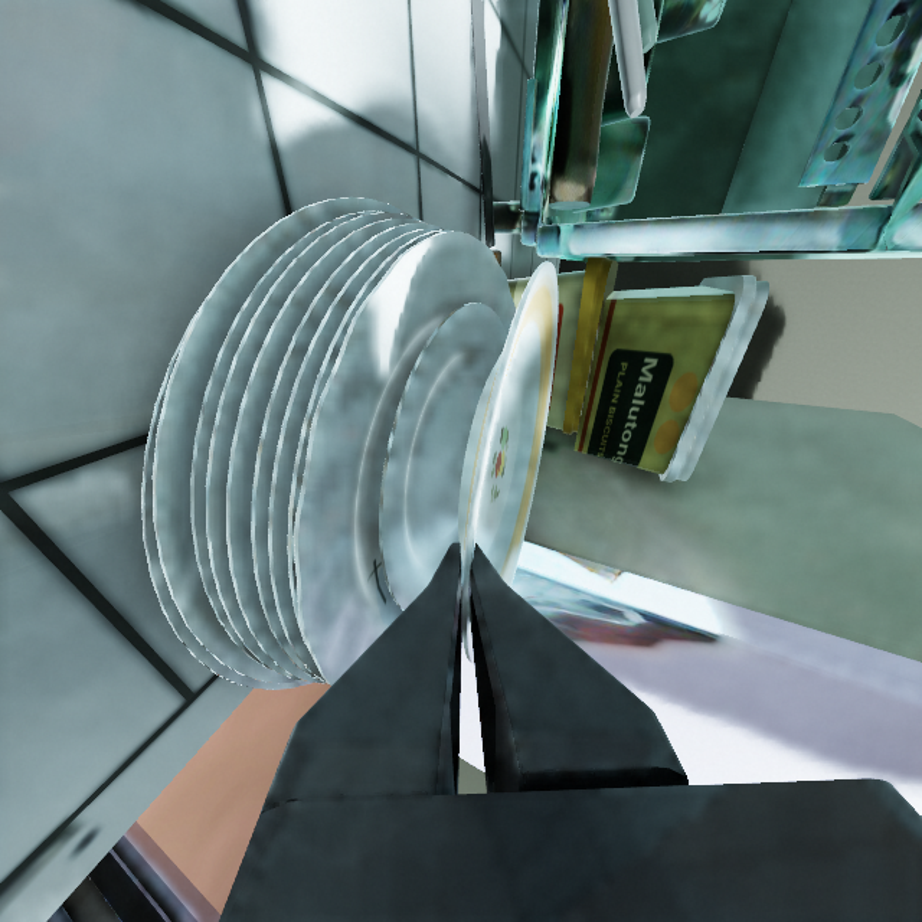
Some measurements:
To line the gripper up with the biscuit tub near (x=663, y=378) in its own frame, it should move 207 millimeters to the right and 23 millimeters up.
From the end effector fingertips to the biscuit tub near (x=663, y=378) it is 309 millimeters.
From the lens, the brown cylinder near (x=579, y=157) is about 261 millimeters away.
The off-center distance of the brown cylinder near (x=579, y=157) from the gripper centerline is 103 millimeters to the right.
